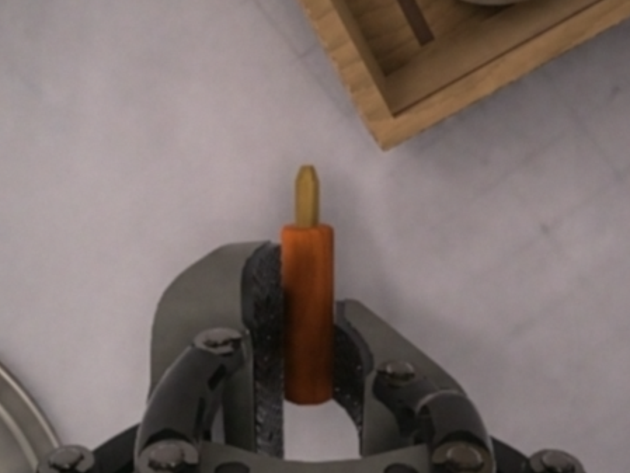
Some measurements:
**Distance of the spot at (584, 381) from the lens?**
approx. 226 mm

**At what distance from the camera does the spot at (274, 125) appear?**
approx. 206 mm

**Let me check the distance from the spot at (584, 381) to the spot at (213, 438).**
approx. 133 mm

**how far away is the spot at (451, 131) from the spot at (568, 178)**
approx. 35 mm

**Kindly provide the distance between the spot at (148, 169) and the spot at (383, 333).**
approx. 79 mm

